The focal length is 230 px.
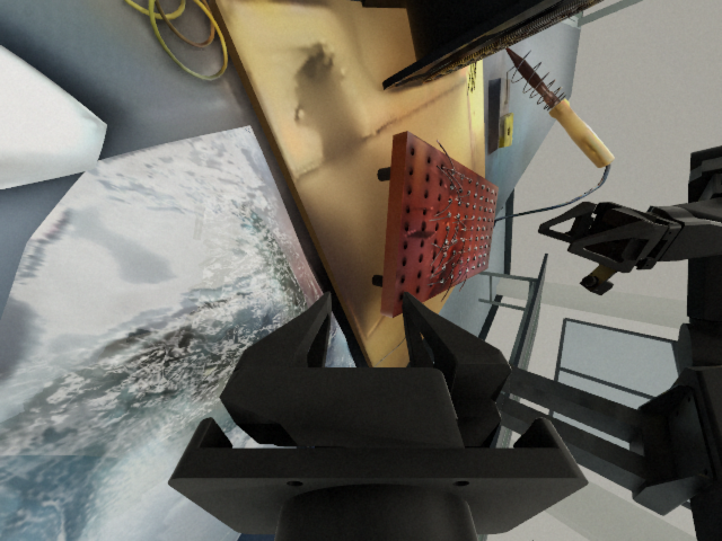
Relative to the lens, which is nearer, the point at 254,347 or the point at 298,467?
the point at 298,467

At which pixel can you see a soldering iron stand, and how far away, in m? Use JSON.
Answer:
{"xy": [501, 95], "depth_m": 0.438}

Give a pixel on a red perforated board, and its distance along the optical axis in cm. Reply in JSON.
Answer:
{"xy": [446, 222], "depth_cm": 25.4}

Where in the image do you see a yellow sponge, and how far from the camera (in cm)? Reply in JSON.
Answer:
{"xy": [507, 126], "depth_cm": 46.5}

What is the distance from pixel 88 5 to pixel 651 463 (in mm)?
851

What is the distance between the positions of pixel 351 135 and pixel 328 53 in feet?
0.17

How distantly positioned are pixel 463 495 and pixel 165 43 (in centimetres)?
21.0

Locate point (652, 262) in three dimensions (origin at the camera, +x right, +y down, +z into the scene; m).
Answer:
(0.378, -0.011, 0.296)

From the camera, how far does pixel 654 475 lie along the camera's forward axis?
1.330ft

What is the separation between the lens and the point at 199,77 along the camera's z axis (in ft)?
0.38

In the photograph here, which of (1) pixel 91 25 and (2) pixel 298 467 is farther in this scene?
(1) pixel 91 25

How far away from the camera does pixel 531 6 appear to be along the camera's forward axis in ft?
0.42

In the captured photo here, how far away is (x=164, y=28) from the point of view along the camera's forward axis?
107 millimetres

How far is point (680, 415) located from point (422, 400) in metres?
0.71

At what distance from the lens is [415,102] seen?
9.82 inches

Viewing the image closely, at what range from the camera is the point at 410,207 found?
192mm

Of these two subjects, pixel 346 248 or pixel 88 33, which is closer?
pixel 88 33

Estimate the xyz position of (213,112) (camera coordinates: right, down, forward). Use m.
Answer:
(-0.081, -0.087, 0.125)

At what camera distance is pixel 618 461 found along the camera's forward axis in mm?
431

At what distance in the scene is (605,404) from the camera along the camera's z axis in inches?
19.85
